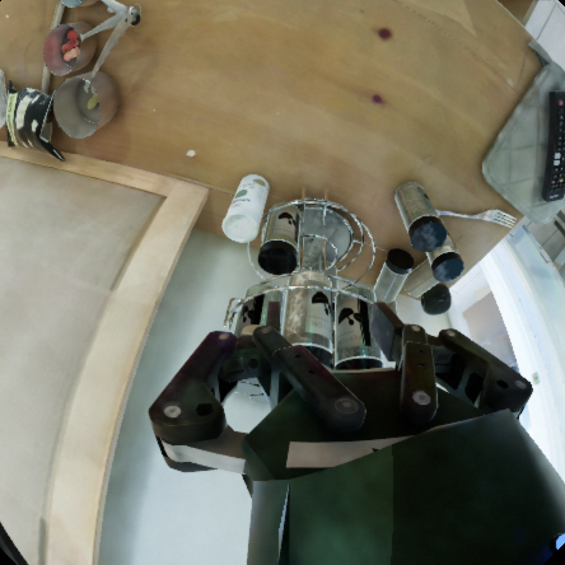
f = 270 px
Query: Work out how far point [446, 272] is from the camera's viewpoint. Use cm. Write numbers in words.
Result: thirty centimetres
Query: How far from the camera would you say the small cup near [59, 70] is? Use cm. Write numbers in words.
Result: eighteen centimetres
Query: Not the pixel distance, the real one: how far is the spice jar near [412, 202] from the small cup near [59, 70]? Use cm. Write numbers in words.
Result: forty-eight centimetres
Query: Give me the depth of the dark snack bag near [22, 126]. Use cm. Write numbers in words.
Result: twenty centimetres
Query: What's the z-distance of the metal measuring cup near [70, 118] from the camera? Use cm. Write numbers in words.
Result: twenty-three centimetres
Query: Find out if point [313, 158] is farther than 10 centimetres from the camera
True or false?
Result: true
